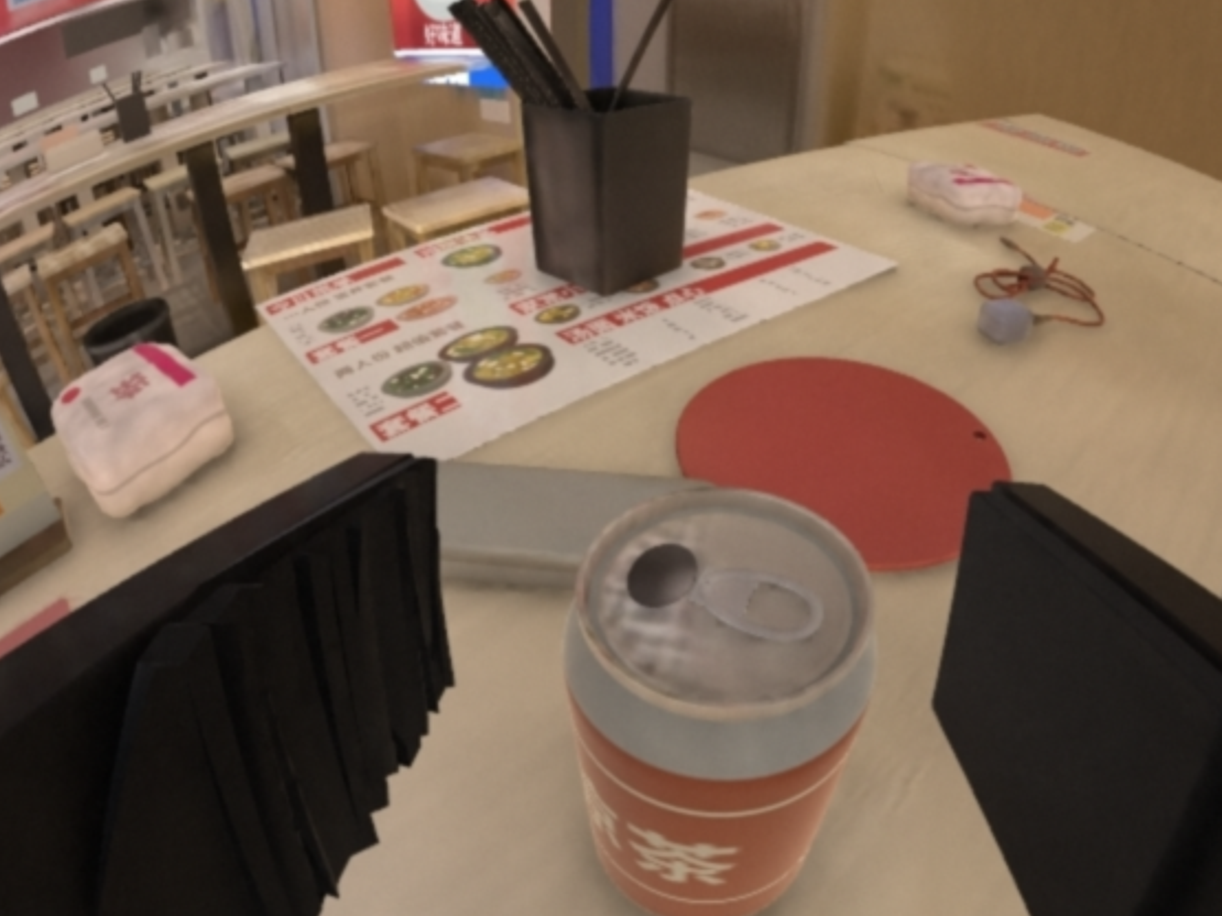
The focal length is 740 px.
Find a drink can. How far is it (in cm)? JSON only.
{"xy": [674, 701], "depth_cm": 12.0}
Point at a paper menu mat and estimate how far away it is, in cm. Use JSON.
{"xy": [421, 353], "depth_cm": 43.4}
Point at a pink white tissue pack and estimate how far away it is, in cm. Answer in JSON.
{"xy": [115, 450], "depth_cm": 29.3}
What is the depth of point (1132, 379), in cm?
45.5
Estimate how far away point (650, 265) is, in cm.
50.3
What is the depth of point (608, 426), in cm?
38.2
